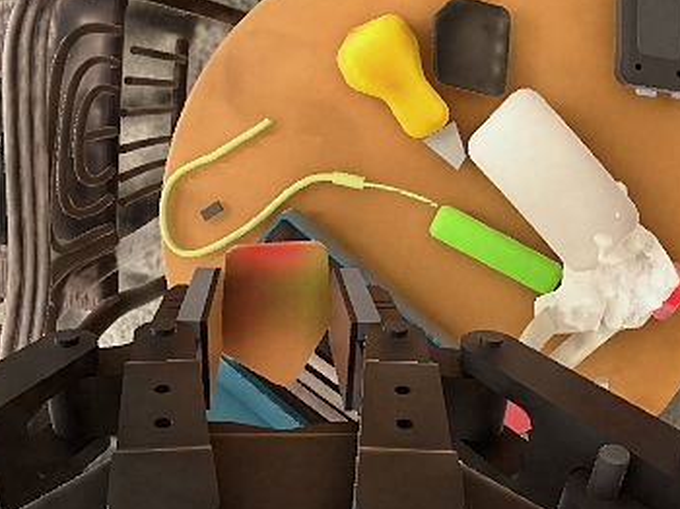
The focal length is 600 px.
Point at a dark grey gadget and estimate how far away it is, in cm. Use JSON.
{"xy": [657, 43], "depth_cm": 22.4}
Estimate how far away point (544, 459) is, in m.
0.086
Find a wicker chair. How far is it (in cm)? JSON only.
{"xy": [45, 261], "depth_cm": 58.0}
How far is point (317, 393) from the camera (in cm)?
29.7
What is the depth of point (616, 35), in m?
0.239
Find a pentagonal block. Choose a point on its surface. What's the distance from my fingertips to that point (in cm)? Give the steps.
Where the fingertips would meet: at (277, 311), depth ≈ 15.4 cm
Pentagonal block: at (288, 288), depth ≈ 15.4 cm
Forward = object depth - fingertip depth = 15.4 - 15.4 = 0.0 cm
Right of the fingertips ≈ 0.3 cm
Down from the fingertips ≈ -0.6 cm
Total distance = √(forward² + right² + down²) = √(0.0² + 0.3² + (-0.6)²) = 0.7 cm
